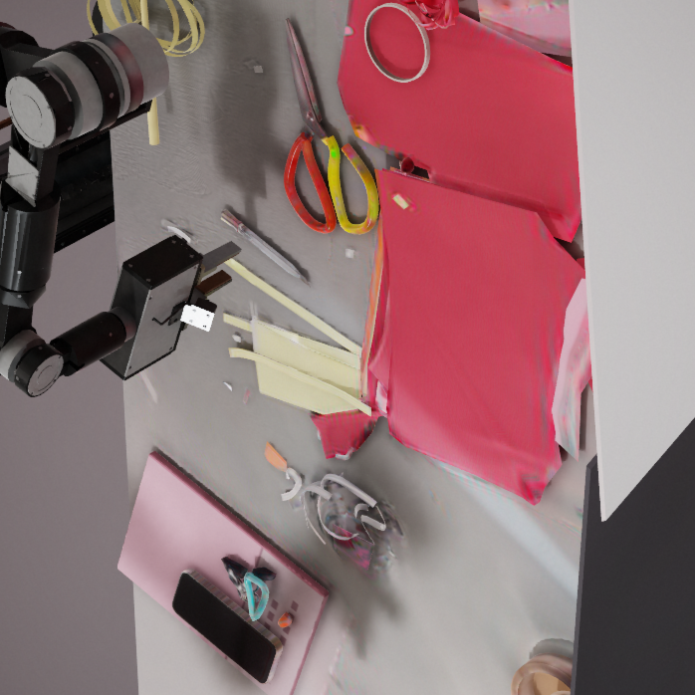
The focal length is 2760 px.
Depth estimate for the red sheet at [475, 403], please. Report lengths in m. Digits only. 2.95
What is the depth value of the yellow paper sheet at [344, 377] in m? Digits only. 3.09
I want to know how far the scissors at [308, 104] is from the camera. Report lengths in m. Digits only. 2.94
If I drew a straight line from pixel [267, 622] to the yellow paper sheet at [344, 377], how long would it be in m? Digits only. 0.40
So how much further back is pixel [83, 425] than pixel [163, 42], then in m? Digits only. 1.65
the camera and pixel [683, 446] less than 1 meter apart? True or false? False
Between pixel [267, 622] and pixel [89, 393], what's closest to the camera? pixel [267, 622]
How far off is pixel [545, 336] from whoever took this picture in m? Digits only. 2.85
